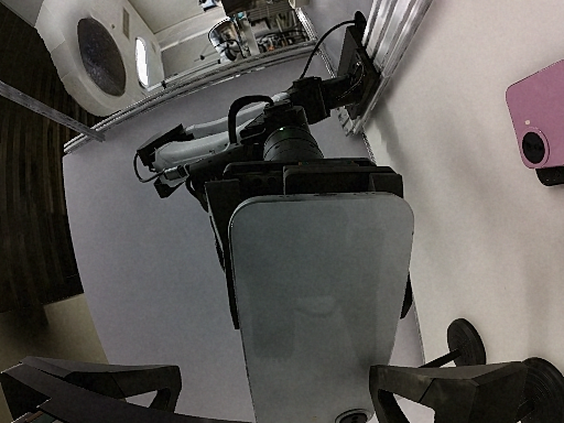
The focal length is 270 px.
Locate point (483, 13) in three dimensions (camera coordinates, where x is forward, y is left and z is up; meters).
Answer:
(0.154, -0.182, 0.179)

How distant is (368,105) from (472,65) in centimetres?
31.3

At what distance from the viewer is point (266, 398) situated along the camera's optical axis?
4.72 inches

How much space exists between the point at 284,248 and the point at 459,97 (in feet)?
0.944

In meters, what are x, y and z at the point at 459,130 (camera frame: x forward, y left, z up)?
(0.271, -0.213, 0.097)

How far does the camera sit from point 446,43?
0.742 ft

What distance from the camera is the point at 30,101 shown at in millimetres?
417

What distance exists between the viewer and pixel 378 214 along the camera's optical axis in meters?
0.096

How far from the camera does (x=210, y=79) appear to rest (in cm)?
70.0

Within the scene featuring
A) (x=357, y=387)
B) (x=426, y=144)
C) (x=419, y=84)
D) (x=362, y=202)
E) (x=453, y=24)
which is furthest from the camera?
(x=426, y=144)

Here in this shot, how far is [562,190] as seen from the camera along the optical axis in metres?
0.141

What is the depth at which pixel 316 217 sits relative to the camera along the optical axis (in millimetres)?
96

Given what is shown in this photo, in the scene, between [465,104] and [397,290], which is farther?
[465,104]

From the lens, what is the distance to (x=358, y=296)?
10.5cm

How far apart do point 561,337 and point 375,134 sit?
51.7 cm

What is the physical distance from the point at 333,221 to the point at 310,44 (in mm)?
768

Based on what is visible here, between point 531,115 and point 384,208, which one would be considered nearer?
point 384,208
